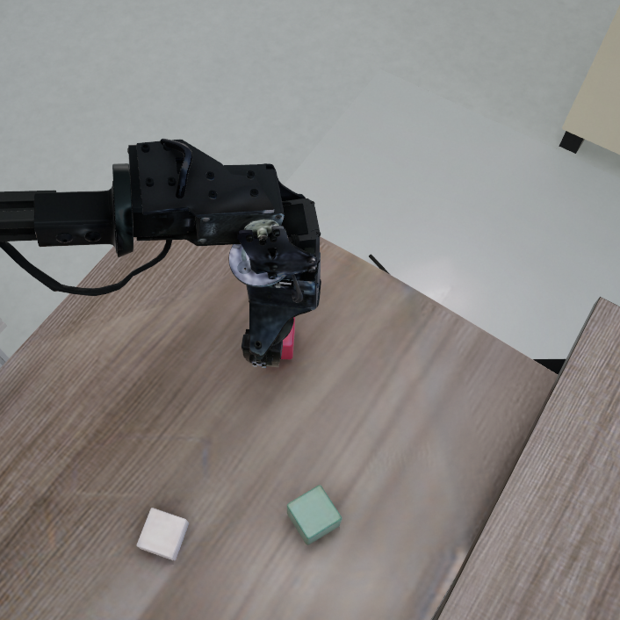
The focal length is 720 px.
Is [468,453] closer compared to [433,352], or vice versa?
[468,453]

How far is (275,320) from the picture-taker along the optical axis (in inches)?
19.39

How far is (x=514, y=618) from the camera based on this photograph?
1.362 feet

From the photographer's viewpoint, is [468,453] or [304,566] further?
[468,453]

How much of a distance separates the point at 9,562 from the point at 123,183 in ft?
1.134

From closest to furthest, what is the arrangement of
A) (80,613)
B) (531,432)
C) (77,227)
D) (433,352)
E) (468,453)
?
(77,227), (531,432), (80,613), (468,453), (433,352)

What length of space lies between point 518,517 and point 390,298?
0.838 feet

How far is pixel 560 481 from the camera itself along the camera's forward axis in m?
0.449

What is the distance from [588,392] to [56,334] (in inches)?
17.14

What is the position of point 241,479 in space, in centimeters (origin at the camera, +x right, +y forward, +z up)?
(-5.6, 57.8, -13.6)

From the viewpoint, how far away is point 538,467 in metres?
0.452

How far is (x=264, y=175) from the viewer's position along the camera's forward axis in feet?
1.314

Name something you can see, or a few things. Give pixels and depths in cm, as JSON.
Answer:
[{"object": "green cube block", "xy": [321, 516], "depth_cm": 53.7}, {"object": "small white block", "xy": [166, 544], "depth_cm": 54.0}]

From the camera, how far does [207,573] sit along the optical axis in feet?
1.795

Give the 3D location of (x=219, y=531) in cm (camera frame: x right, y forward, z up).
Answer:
(-7.0, 56.0, -17.1)

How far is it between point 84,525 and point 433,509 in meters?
0.272

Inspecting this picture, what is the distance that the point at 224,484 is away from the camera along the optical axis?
1.891 ft

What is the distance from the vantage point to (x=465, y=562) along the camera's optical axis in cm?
42.8
